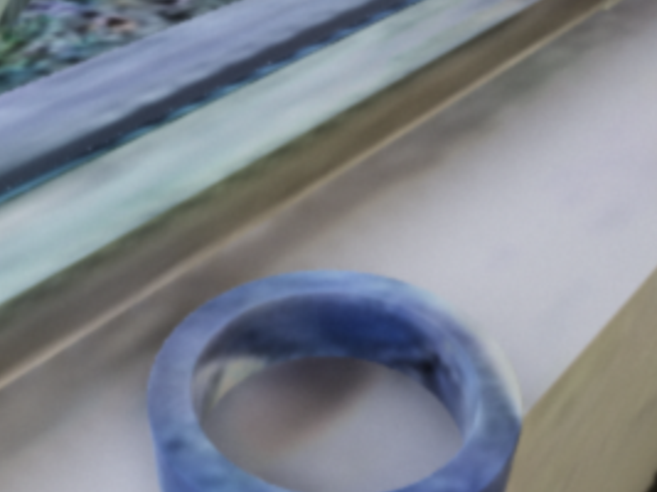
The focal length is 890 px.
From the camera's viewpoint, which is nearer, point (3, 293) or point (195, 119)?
point (3, 293)

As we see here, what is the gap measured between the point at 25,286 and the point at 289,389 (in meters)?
0.085

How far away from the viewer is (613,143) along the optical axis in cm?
41.2

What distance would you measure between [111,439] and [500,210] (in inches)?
7.28

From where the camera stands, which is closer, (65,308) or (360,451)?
(360,451)

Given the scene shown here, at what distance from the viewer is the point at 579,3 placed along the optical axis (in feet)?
1.675

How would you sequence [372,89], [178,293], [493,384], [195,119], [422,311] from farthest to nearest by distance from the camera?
1. [372,89]
2. [195,119]
3. [178,293]
4. [422,311]
5. [493,384]

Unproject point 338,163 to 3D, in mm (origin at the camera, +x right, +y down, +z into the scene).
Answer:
(4, -34, 375)

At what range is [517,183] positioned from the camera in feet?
1.251

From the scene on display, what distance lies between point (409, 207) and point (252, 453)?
143 millimetres

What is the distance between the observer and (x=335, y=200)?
1.199 ft

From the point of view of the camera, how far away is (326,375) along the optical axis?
283mm

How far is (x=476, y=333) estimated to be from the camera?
260 millimetres

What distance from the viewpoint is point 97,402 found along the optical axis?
0.883ft

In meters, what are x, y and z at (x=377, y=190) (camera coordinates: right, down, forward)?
(0.020, -0.022, 0.373)

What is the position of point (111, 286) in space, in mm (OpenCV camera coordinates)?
(-71, 14, 292)

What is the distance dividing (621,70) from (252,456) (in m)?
0.320

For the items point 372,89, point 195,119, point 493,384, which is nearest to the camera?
point 493,384

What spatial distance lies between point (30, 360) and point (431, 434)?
126 millimetres

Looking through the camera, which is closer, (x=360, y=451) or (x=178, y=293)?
(x=360, y=451)

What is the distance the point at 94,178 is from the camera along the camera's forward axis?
0.315 meters

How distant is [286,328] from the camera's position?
278mm

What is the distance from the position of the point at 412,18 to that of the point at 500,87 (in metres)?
0.056
